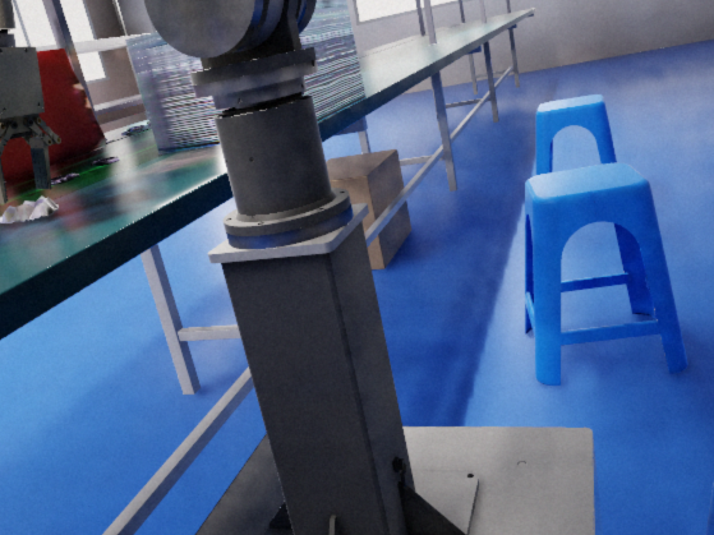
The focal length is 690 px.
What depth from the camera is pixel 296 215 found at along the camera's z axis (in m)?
0.671

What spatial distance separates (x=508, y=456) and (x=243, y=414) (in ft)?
3.367

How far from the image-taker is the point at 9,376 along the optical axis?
7.946 feet

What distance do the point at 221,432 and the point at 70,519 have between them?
40.1cm

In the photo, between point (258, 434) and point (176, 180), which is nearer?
point (176, 180)

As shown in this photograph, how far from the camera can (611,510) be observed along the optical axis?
4.109 feet

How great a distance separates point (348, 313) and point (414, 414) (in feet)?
3.397

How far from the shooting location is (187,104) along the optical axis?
47.97 inches

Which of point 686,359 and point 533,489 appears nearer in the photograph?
point 533,489

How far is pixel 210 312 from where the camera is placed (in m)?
2.639

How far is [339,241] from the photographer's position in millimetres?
669

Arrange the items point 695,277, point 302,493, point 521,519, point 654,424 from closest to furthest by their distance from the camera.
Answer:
point 302,493
point 521,519
point 654,424
point 695,277

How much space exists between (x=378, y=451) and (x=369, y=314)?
149mm

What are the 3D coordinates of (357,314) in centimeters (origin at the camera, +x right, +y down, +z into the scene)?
(0.0, 4.9, 72.4)

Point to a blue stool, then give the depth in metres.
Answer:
(547, 210), 1.579 metres

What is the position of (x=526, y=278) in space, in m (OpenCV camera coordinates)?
(0.465, 0.031, 1.904)

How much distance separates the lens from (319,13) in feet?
4.273

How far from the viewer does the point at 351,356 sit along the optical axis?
70.0 centimetres
